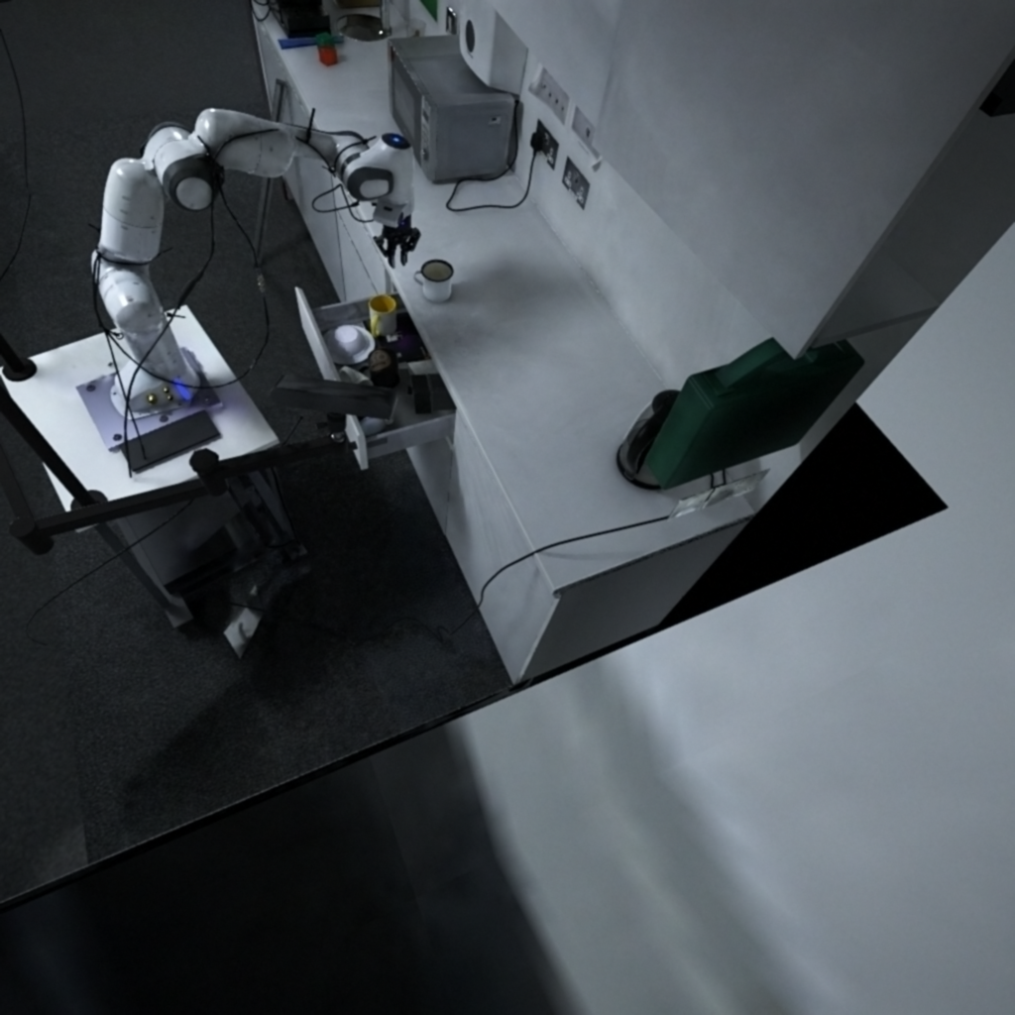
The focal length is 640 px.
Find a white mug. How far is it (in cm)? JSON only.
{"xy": [437, 282], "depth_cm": 182.4}
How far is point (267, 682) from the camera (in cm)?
213.5
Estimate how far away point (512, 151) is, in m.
2.227
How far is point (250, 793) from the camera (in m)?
1.959
